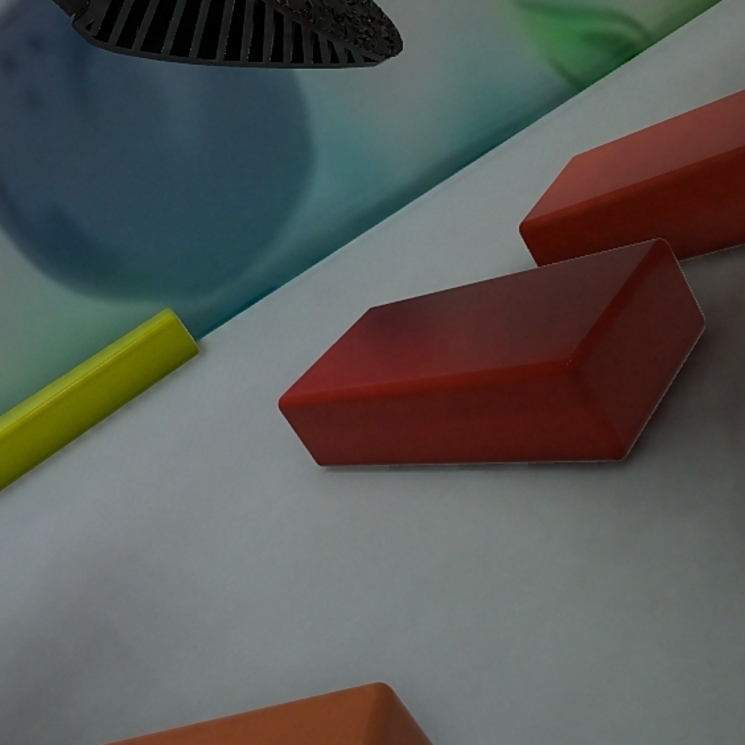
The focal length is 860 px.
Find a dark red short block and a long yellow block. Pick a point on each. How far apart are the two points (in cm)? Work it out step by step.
Dark red short block: at (610, 338), depth ≈ 10.4 cm
Long yellow block: at (21, 425), depth ≈ 26.6 cm
Offset in the image plane ≈ 13.0 cm
Depth offset = 26.6 - 10.4 = 16.2 cm
Distance = √(offset in the image plane² + depth offset²) = √(13.0² + 16.2²) = 20.8 cm
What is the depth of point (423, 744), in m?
0.072
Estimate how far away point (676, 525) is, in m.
0.091
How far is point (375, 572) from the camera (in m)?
0.115
